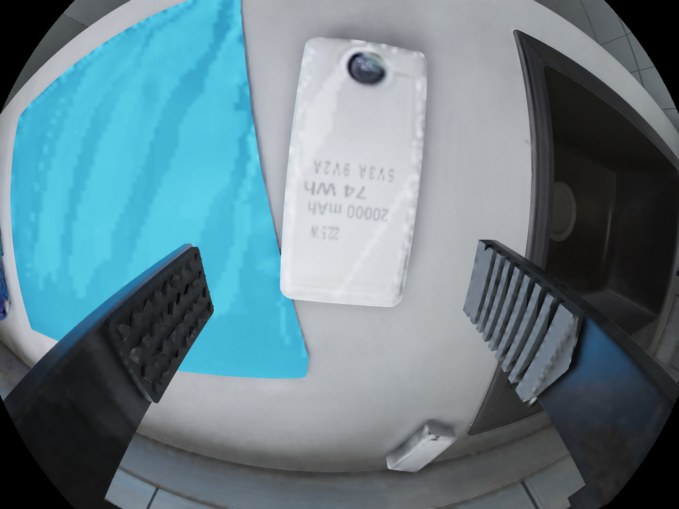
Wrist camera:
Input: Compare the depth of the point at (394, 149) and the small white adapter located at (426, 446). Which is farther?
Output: small white adapter located at (426, 446)
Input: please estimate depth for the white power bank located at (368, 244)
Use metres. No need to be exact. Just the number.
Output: 0.13
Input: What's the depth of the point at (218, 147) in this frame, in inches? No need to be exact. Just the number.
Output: 5
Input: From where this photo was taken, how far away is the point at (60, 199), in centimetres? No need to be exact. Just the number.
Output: 13
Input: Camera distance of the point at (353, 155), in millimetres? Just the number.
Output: 116
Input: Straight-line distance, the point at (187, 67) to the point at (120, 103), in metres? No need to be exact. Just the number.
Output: 0.07
